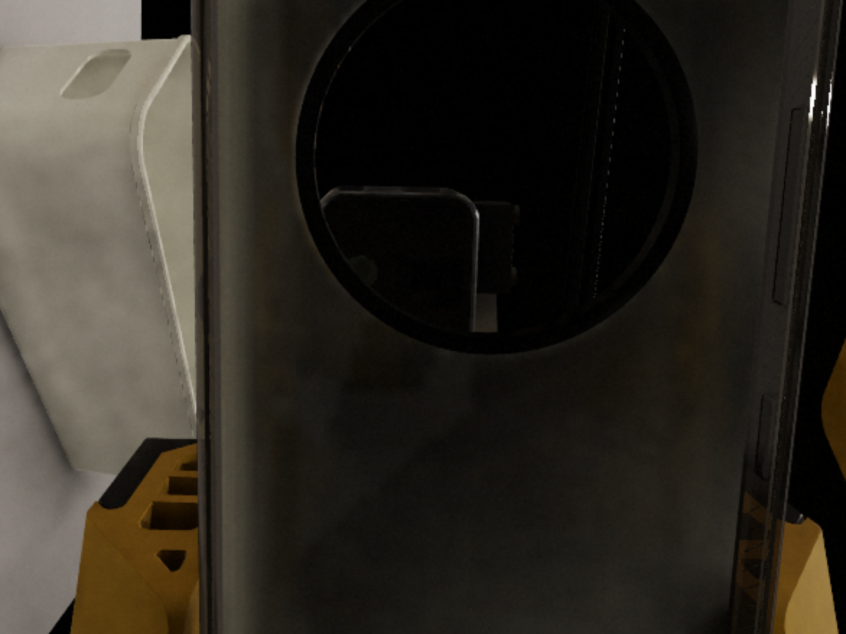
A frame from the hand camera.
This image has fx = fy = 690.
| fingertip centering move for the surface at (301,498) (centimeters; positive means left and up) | [+1, -3] |
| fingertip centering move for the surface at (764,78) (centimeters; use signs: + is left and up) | [-5, +2] |
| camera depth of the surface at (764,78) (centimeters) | 9 |
